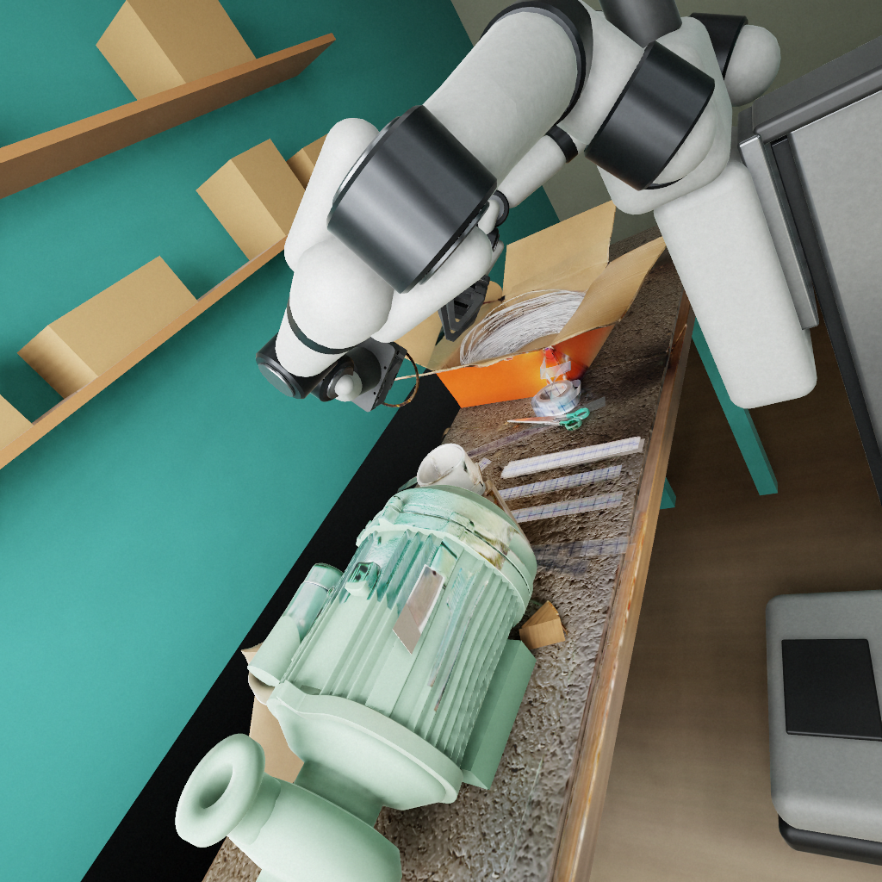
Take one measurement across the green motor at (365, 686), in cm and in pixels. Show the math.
Actual span ≈ 26.3 cm
Opposite edges: (267, 636), (501, 757)
Apparent span = √((501 - 267)² + (757 - 636)²) = 263 px
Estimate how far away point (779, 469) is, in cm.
185.2
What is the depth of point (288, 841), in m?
0.44
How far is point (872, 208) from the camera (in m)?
0.56
